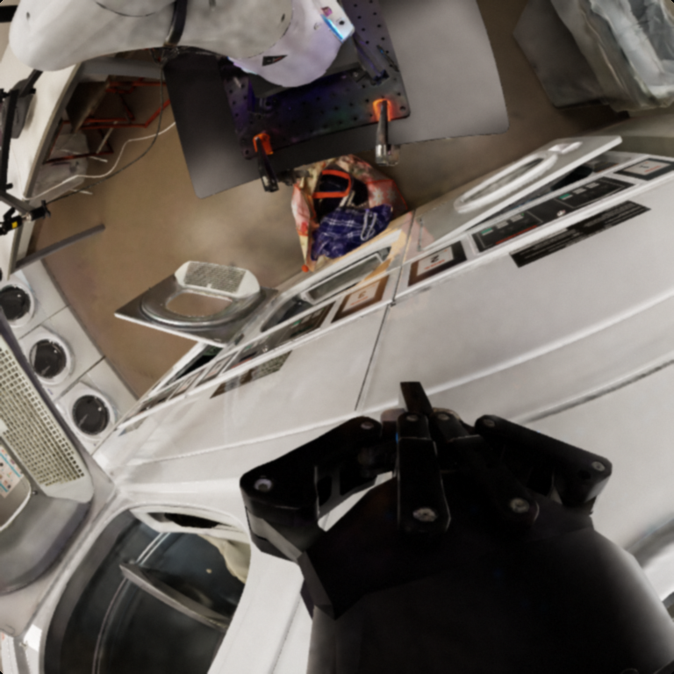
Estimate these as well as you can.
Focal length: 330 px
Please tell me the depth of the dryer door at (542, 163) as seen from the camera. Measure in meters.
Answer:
0.612 meters
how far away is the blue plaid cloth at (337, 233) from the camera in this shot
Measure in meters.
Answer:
1.302 meters
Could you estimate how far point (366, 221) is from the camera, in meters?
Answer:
1.290 meters
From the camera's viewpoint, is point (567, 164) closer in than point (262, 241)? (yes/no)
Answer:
yes
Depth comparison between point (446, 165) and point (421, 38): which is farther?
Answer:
point (446, 165)
